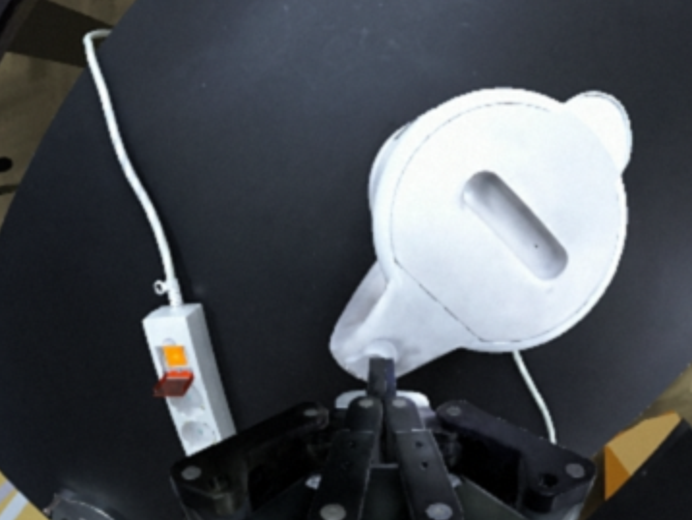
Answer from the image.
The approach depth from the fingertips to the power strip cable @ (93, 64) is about 166mm.
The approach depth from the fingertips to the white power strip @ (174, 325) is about 143mm.
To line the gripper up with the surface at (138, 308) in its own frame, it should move 244mm left and 33mm down.
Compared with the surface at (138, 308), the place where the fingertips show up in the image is lower.
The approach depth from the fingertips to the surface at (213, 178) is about 180mm.
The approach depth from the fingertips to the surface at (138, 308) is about 183mm.
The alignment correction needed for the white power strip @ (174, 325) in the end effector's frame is 180mm left and 34mm down.
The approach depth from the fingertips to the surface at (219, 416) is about 155mm.
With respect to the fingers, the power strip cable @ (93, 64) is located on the left.
